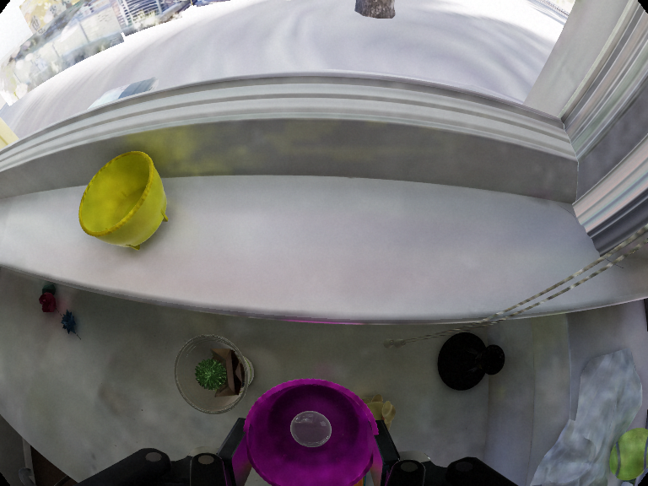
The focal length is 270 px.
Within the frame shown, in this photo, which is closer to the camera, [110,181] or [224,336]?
[110,181]

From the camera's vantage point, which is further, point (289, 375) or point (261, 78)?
point (289, 375)

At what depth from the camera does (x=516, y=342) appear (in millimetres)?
306

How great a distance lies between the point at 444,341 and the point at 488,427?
0.583ft

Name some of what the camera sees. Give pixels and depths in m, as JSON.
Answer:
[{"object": "yellow cup", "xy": [133, 202], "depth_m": 0.157}, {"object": "clear glass gem", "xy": [305, 431], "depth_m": 0.116}, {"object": "black candle holder", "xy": [464, 369], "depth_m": 0.348}, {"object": "green spiky ball", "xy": [205, 372], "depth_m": 0.275}]

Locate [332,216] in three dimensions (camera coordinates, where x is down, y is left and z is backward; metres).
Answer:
(-0.015, -0.005, -0.155)

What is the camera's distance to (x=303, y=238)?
0.15 m

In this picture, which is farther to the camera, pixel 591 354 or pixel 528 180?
pixel 591 354

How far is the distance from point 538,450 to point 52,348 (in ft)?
2.84

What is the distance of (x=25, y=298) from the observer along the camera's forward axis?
0.40 metres

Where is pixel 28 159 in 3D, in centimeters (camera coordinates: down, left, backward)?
(-7.4, 26.1, -13.0)

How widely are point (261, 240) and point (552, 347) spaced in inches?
12.13

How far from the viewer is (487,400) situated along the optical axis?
34.3 cm

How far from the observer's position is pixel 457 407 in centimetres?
34.4

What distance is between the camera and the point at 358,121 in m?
0.12

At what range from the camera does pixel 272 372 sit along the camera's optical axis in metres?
0.38

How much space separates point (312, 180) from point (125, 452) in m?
0.56

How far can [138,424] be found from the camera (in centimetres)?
32.2
